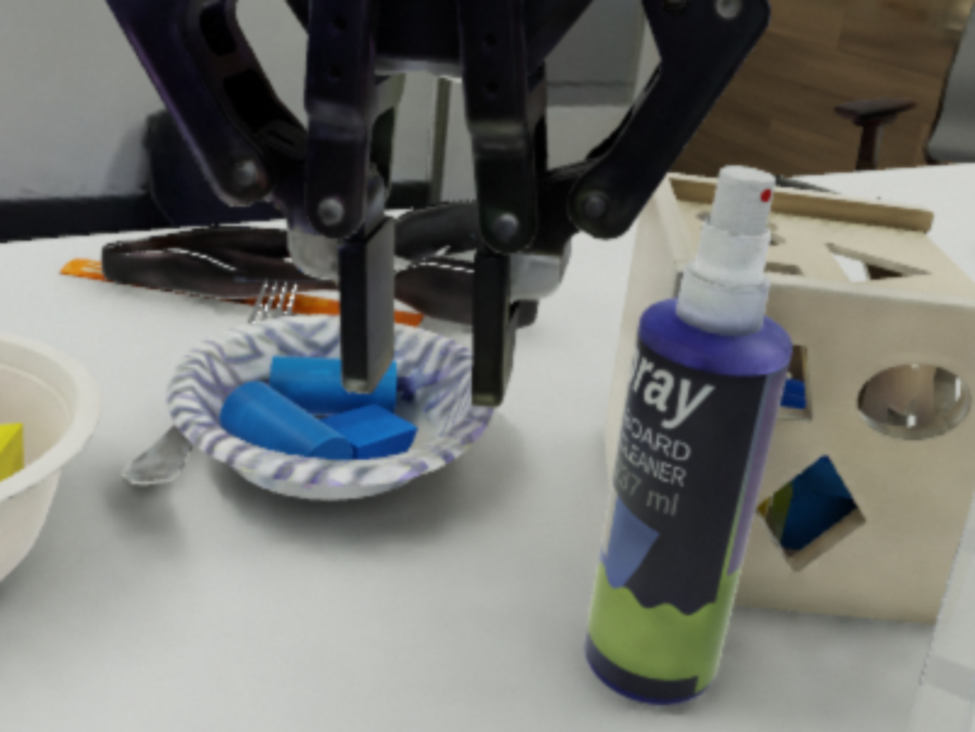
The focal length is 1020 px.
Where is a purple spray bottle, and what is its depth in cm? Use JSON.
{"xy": [650, 567], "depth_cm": 33.8}
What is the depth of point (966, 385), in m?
0.383
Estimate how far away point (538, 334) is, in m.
0.643
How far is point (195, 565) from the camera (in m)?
0.396
